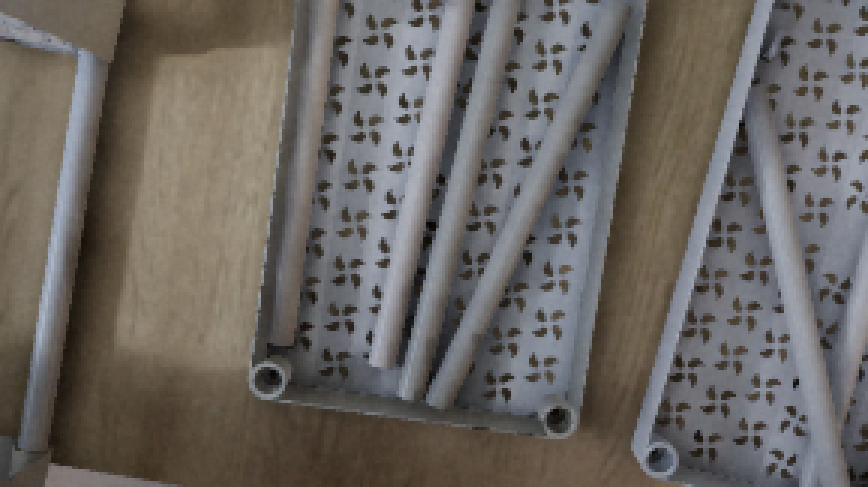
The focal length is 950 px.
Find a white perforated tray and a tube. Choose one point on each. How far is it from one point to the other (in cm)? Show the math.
White perforated tray: at (608, 139), depth ≈ 57.7 cm
Tube: at (421, 335), depth ≈ 57.3 cm
Gap in the image plane ≈ 16.4 cm
Depth gap = 57.7 − 57.3 = 0.4 cm
Straight-line distance = √(gap in the image plane² + depth gap²) = √(16.4² + 0.4²) = 16.4 cm
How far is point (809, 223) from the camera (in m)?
0.59
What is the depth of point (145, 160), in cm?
57.8
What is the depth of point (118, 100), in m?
0.57
